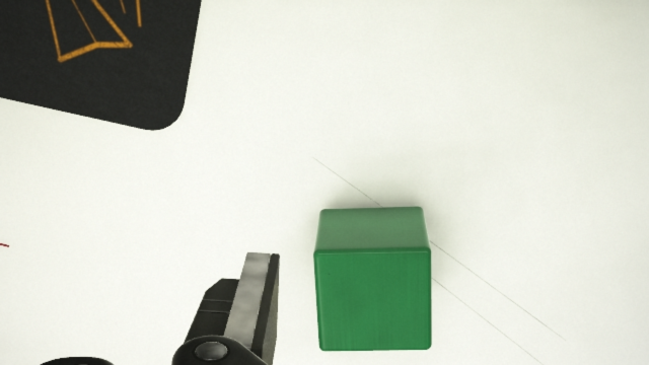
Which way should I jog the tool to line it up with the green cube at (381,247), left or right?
Left.
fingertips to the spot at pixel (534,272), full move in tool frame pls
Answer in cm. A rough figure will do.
6 centimeters right, then 9 centimeters down, then 17 centimeters forward.
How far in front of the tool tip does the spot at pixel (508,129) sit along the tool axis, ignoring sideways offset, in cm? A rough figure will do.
17 centimeters.
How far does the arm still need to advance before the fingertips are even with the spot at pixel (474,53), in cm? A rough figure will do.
17 centimeters.
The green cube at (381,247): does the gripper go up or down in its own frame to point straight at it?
Down.
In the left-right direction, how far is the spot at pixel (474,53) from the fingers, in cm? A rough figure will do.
3 centimeters right.
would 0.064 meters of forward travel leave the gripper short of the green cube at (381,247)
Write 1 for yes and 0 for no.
1
